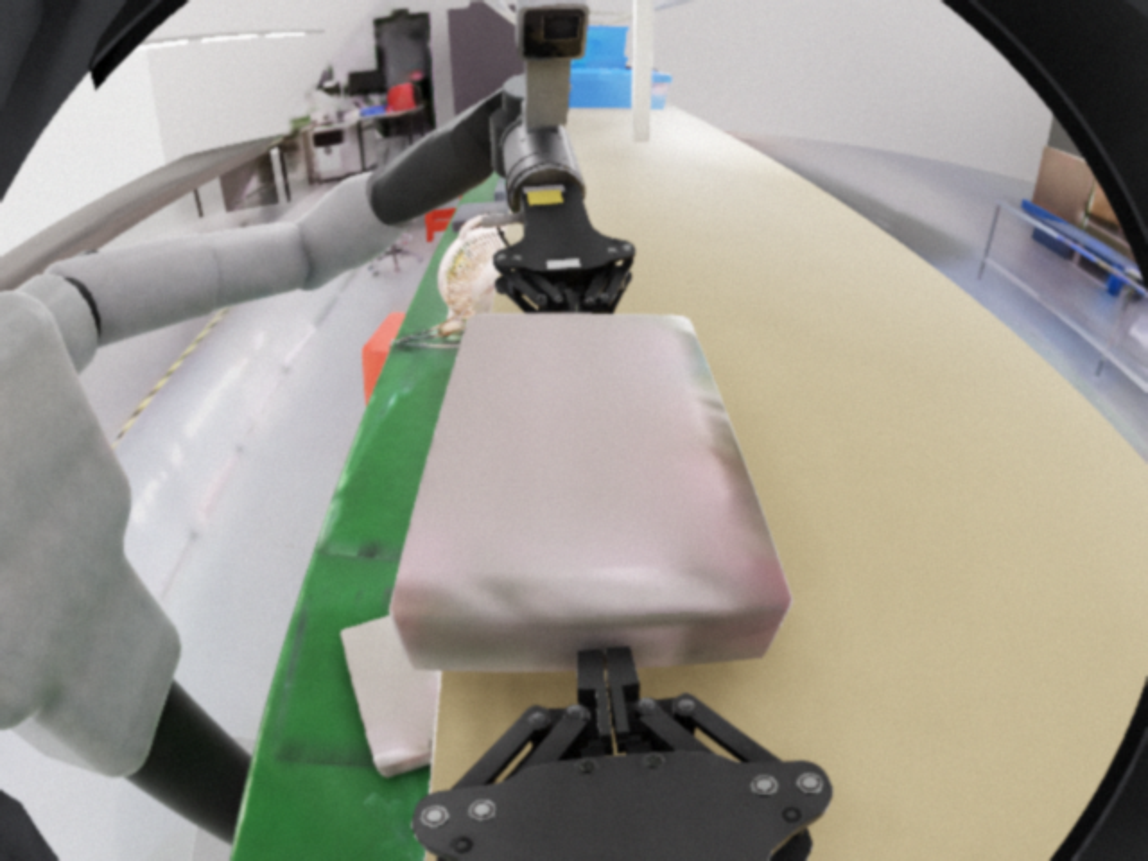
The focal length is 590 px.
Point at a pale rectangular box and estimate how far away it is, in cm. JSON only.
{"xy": [560, 506], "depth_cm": 19.5}
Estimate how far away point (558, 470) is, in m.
0.210
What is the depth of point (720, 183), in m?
0.816
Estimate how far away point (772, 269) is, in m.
0.530
